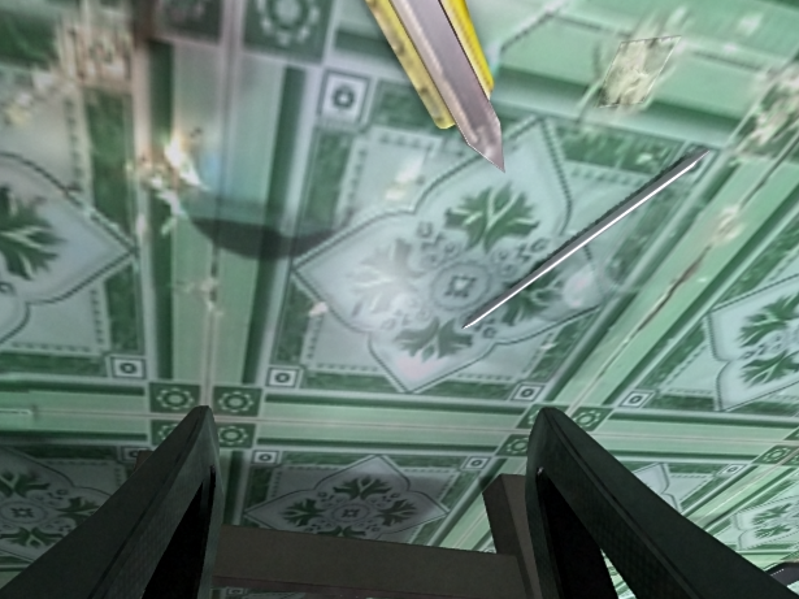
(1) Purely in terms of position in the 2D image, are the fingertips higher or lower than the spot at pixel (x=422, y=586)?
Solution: higher
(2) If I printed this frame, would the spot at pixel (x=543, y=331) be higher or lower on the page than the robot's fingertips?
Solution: higher
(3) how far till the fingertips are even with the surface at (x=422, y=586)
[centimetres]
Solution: 10.9
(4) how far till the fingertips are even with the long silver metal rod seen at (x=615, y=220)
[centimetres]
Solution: 19.5
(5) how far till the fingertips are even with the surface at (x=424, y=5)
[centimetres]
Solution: 16.5
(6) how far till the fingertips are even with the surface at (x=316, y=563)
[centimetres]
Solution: 11.6
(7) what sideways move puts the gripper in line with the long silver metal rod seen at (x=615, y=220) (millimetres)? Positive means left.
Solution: -150
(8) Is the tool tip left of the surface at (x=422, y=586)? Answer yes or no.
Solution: yes
